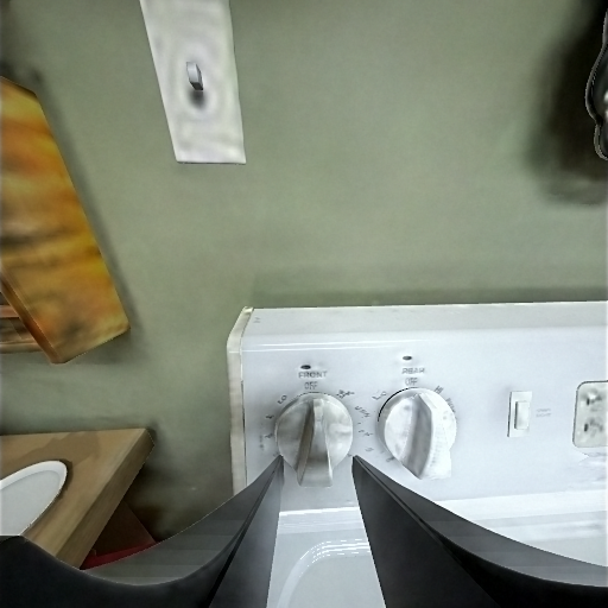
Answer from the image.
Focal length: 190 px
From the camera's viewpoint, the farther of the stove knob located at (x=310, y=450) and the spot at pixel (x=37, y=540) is the spot at pixel (x=37, y=540).
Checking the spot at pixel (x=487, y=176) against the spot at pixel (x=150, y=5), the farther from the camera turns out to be the spot at pixel (x=487, y=176).
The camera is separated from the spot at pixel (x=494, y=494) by 14.4 cm.
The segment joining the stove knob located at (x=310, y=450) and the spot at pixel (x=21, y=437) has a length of 52.3 cm.
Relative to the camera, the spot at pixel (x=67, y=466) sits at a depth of 27.1 cm.
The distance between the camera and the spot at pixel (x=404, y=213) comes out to 22.1 cm.
